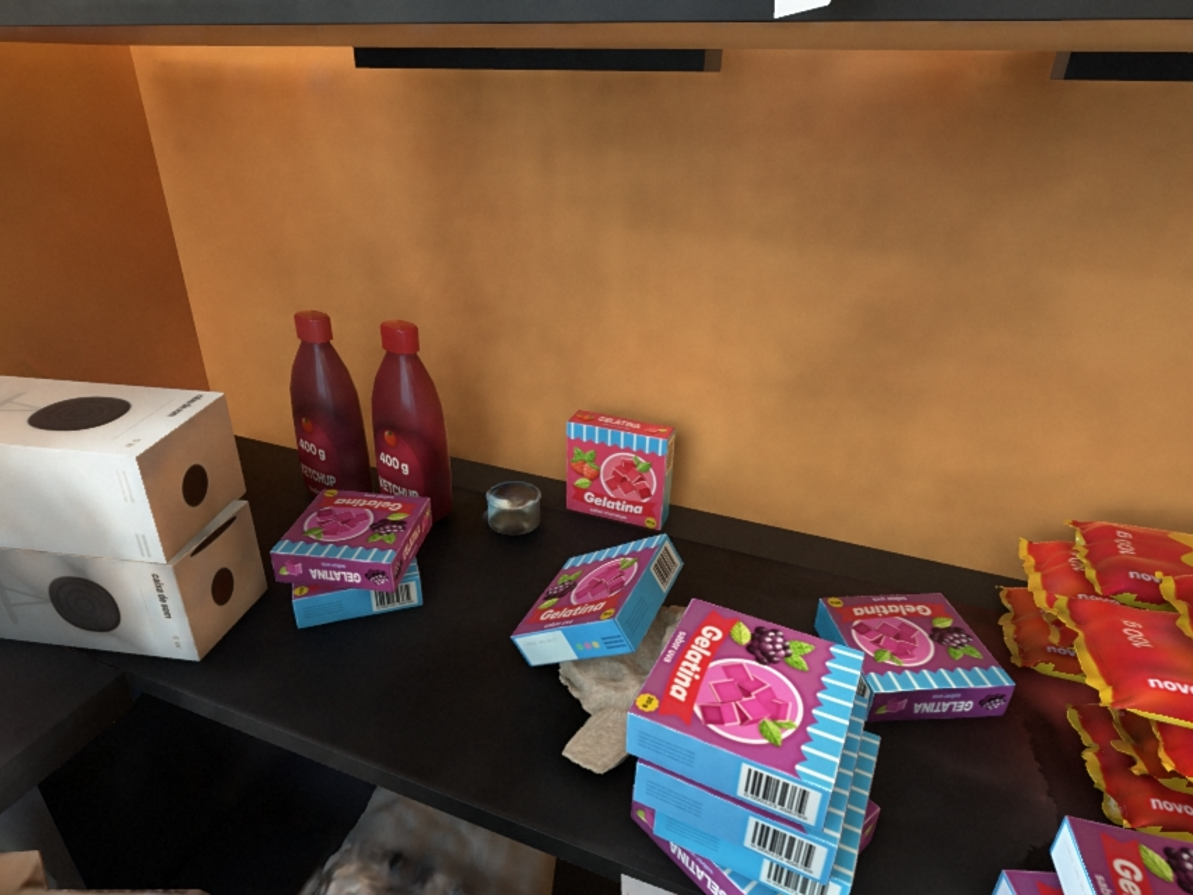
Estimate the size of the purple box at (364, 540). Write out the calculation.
Physical size ≈ 9.6 cm
Edge pixels: (285, 533), (419, 546)
Apparent size = √((419 - 285)² + (546 - 533)²) = 135 px
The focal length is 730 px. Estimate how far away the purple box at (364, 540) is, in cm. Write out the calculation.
Distance from the camera = focal length · physical size / apparent size = 730 · 9.6 / 135 = 51.9 cm
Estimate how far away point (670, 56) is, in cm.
47.2
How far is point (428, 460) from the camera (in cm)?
60.7
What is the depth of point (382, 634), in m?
0.52
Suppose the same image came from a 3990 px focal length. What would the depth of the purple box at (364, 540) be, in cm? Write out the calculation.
Distance from the camera = focal length · physical size / apparent size = 3990 · 9.6 / 135 = 283.7 cm
